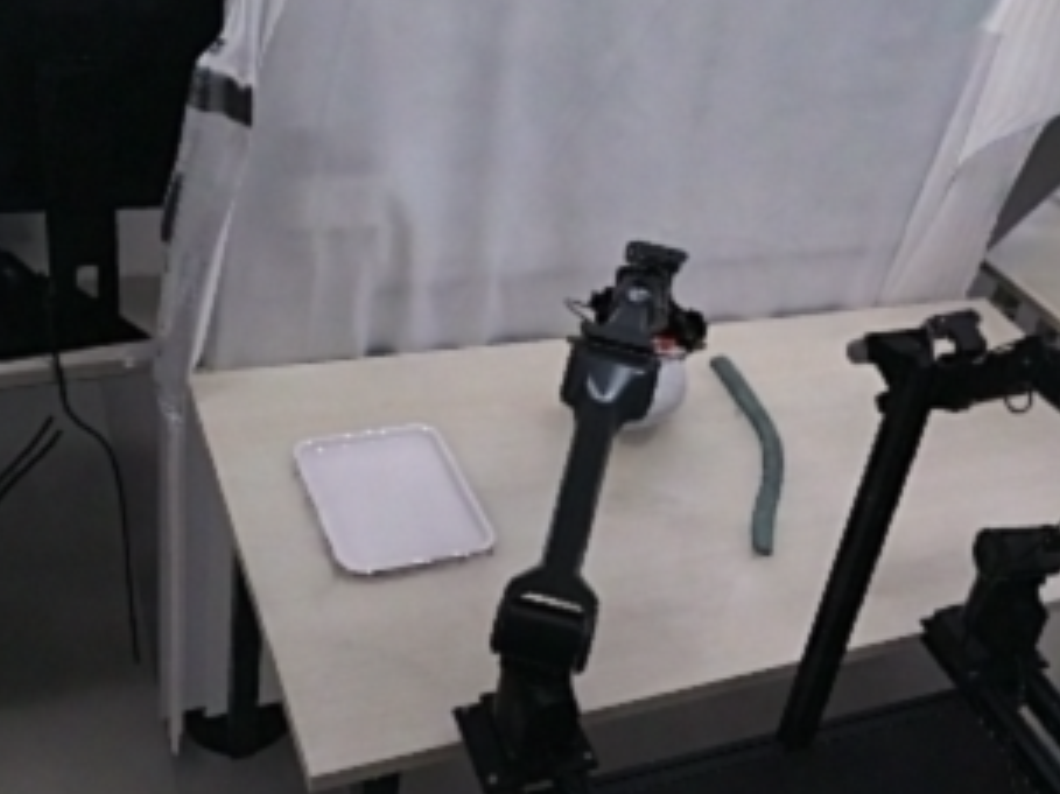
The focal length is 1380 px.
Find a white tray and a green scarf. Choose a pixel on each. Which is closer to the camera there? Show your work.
White tray: at (435, 519), depth ≈ 174.2 cm
Green scarf: at (771, 452), depth ≈ 197.5 cm
Comparison: 174.2 < 197.5
Closer to the camera: white tray
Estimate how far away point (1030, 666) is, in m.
1.68
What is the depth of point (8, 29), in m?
1.69
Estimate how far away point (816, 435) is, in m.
2.08
